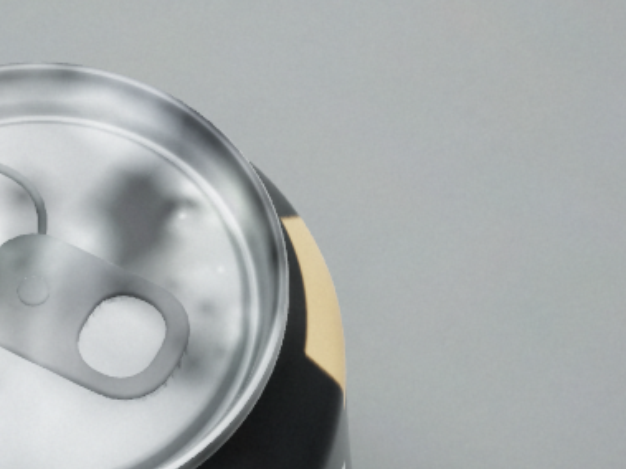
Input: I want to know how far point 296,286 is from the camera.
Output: approximately 0.377 meters
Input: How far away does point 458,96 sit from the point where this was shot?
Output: approximately 0.517 meters
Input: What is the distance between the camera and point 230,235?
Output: approximately 0.377 meters
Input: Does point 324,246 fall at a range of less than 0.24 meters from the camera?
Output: no
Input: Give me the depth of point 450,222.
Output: approximately 0.506 meters
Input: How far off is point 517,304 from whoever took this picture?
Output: approximately 0.500 meters
